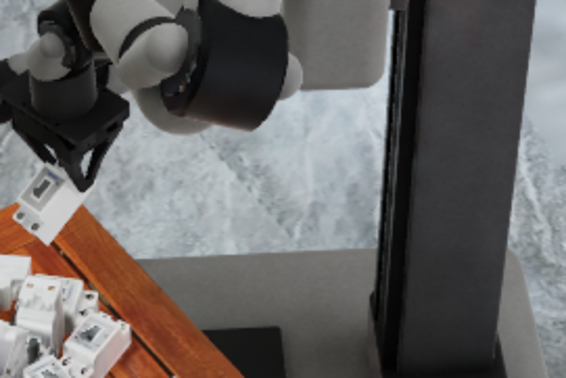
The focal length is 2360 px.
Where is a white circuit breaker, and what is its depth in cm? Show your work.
Position in the image: (55, 191)
Edges: (29, 181), (71, 215)
Span in pixels = sqrt((71 - 29)^2 + (215 - 181)^2) = 54 px
Physical span ≈ 4.9 cm
Depth = focal length * physical span / span in pixels = 2360 * 4.9 / 54 = 214.1 cm
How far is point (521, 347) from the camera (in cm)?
255.9
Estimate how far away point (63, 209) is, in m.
2.094
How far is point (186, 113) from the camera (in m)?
1.628
